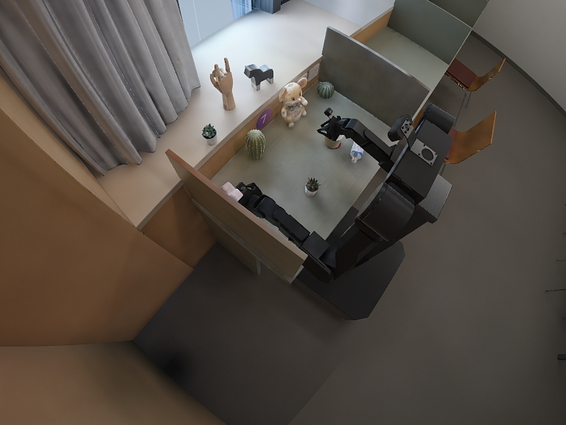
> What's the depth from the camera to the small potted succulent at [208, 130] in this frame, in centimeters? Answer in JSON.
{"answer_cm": 111.5}
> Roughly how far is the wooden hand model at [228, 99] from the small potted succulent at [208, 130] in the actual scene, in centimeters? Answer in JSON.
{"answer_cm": 19.5}
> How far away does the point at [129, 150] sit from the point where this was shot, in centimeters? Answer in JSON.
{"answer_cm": 102.5}
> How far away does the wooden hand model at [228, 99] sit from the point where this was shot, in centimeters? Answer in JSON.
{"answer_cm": 119.8}
